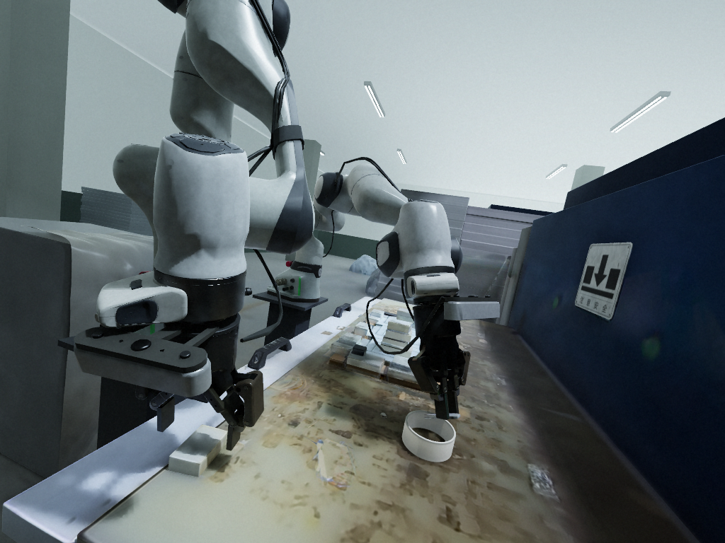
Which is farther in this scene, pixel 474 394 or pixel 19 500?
pixel 474 394

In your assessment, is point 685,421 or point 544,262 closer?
point 685,421

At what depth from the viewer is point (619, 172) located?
1043mm

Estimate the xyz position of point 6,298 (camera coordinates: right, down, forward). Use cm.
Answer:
(-145.5, 11.1, 120.7)

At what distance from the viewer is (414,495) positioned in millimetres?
378

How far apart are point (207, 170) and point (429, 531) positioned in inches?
17.55

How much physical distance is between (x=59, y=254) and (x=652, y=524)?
1.724 metres

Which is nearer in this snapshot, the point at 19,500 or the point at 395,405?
the point at 19,500

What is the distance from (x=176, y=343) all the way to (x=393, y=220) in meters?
0.566

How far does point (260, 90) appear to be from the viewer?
0.391 m

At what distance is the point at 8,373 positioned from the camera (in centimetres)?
124.4

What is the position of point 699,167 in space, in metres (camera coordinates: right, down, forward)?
(0.583, -0.179, 0.510)

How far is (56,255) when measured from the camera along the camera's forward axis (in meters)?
1.103

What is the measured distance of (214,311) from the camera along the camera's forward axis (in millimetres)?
300

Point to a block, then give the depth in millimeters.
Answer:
[192, 451], 363 millimeters

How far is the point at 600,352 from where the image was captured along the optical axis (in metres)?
0.689

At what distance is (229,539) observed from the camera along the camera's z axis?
0.291 m

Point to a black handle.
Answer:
(262, 353)

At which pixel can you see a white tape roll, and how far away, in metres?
[435,455], 0.441 metres

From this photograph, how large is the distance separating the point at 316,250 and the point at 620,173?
1127 millimetres
